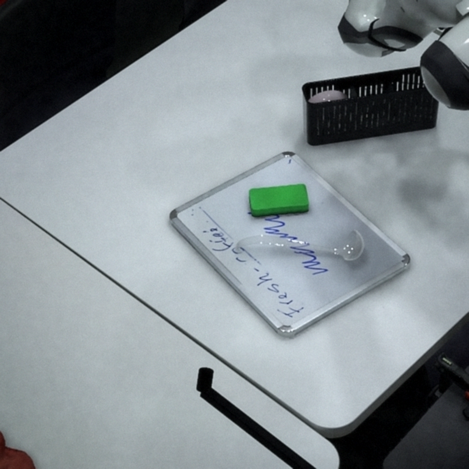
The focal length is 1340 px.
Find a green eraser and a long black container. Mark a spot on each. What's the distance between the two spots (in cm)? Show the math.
Green eraser: at (259, 204), depth ≈ 241.2 cm
Long black container: at (390, 108), depth ≈ 252.8 cm
Offset across the image ≈ 30.9 cm
Depth offset = 252.8 − 241.2 = 11.6 cm
Total distance = √(offset across the image² + depth offset²) = √(30.9² + 11.6²) = 33.0 cm
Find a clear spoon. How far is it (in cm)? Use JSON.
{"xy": [349, 252], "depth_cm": 234.8}
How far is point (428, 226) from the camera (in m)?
2.409
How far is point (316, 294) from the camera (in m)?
2.289
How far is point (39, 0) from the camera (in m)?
2.823
